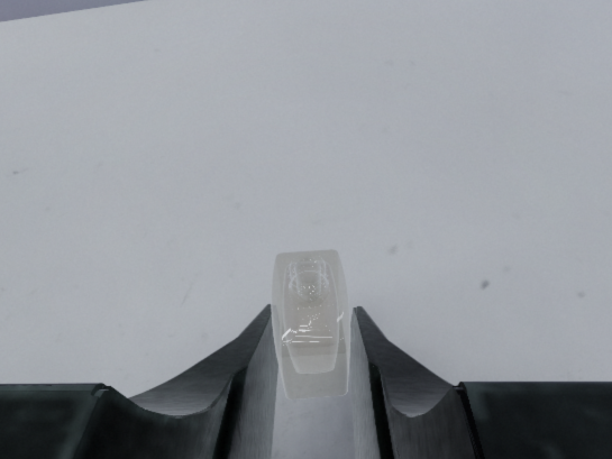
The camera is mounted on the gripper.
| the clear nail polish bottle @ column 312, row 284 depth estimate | 11.2 cm |
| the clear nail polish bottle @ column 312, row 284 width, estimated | 2.0 cm |
